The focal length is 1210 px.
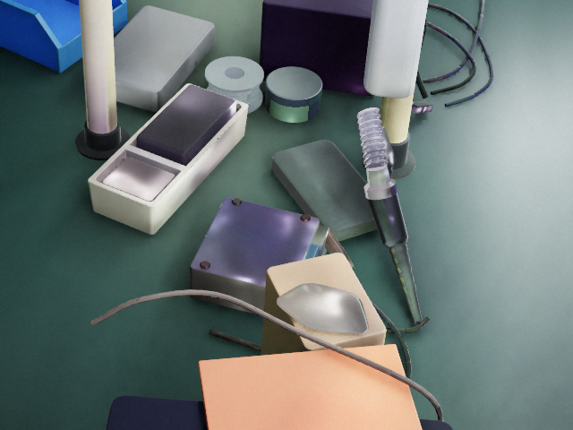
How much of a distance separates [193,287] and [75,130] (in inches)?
9.96

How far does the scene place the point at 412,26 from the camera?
1009 millimetres

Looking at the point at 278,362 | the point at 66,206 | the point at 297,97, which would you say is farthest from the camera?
the point at 297,97

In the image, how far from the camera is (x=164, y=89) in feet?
3.855

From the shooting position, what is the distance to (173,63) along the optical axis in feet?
3.945

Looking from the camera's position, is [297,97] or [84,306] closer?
[84,306]

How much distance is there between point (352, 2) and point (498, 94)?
18.4 cm

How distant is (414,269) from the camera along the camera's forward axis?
104.1 cm

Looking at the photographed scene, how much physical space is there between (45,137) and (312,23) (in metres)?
0.280

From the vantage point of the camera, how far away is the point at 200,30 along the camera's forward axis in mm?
1248

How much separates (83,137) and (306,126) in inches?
8.46

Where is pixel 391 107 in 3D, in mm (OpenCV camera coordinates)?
(95, -97, 1091)

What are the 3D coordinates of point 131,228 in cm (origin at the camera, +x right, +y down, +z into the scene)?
(-13.6, 1.2, 105.9)

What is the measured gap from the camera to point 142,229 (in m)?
1.053

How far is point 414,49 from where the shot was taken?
1.027 m

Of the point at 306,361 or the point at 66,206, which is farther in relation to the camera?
the point at 66,206

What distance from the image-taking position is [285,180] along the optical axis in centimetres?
110.2

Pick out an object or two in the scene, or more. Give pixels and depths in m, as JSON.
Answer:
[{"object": "round tin", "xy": [297, 101], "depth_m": 1.165}, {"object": "soldering iron", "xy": [390, 216], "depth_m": 1.020}]
